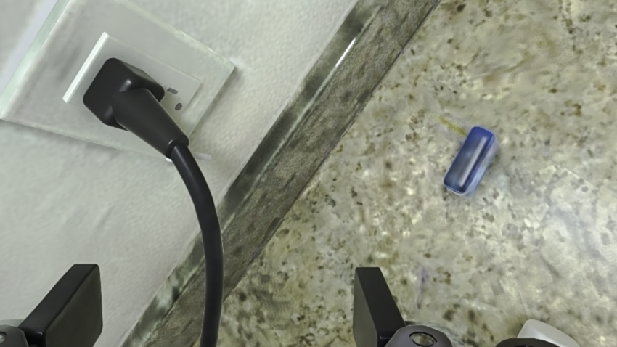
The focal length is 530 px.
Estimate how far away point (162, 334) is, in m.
0.388
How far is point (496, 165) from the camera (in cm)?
36.0
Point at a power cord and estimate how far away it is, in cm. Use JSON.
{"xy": [215, 284], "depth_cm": 22.0}
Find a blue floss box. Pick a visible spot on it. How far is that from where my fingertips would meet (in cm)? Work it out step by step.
Where the fingertips would meet: at (230, 284), depth ≈ 15.9 cm
Blue floss box: at (459, 178), depth ≈ 33.1 cm
Forward = object depth − fingertip depth = 33.1 − 15.9 = 17.2 cm
Right of the fingertips ≈ 12.9 cm
Down from the fingertips ≈ -2.2 cm
Total distance = √(forward² + right² + down²) = √(17.2² + 12.9² + (-2.2)²) = 21.6 cm
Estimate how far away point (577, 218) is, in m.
0.332
